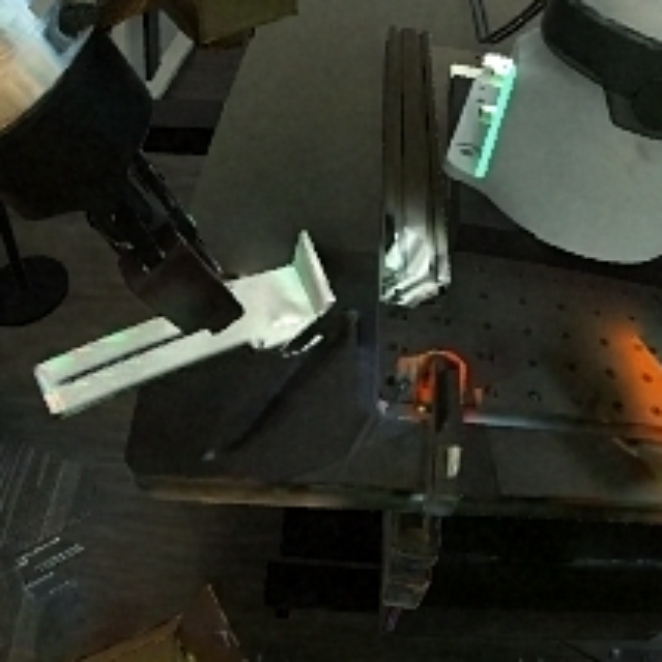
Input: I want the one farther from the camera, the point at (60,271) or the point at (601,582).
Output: The point at (60,271)
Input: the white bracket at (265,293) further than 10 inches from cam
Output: Yes
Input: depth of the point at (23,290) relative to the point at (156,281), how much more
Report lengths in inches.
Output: 50.2 inches
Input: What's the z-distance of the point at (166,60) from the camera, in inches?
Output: 83.8 inches
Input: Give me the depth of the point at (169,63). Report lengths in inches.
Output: 83.2 inches
